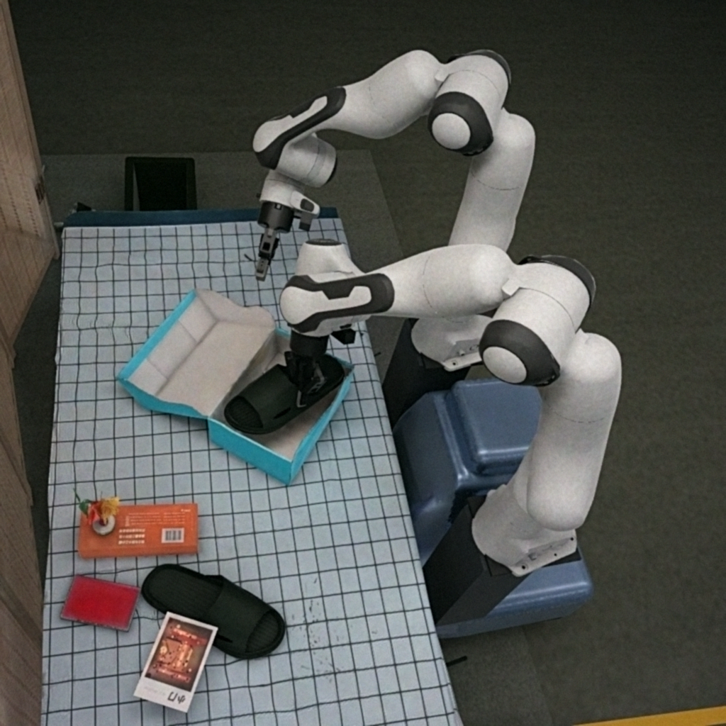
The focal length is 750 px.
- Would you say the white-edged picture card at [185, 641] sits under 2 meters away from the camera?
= yes
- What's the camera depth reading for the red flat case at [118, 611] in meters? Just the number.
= 1.34
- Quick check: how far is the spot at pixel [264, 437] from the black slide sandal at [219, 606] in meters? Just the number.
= 0.38
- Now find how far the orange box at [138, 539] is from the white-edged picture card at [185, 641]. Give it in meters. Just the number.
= 0.22
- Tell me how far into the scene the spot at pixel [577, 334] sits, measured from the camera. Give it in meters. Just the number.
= 1.06
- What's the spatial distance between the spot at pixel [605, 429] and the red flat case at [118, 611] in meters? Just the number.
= 0.90
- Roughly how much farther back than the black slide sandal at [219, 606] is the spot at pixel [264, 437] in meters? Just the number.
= 0.27
